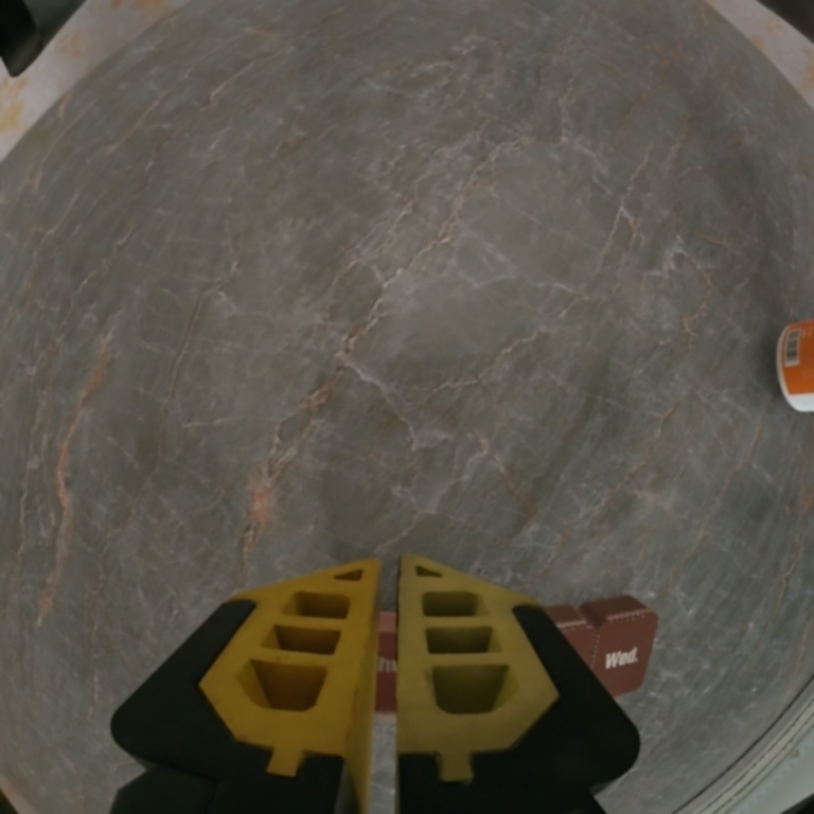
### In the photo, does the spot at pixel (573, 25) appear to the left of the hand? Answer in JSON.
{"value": false}

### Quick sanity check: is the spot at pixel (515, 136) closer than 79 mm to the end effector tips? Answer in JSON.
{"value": false}

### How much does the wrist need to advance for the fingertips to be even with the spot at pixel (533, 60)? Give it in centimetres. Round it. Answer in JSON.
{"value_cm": 14}

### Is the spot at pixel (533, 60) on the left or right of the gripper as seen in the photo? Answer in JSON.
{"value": "right"}

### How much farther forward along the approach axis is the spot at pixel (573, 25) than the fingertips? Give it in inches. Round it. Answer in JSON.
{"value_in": 6}

